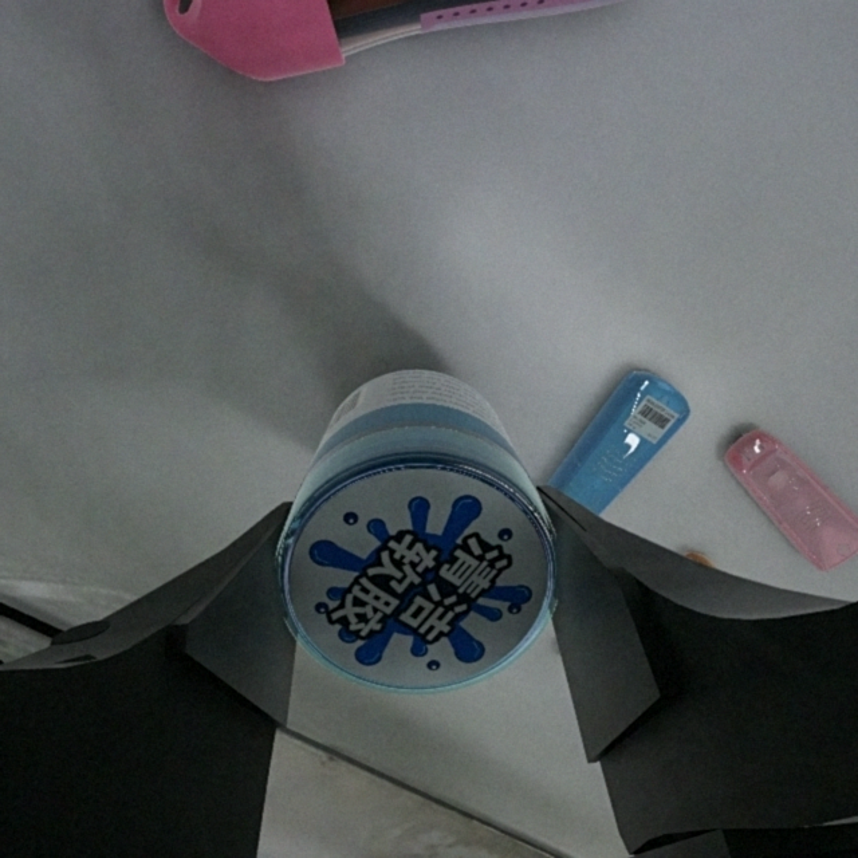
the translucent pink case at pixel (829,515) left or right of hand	right
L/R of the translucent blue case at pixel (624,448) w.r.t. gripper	right
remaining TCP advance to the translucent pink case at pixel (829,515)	0.036m
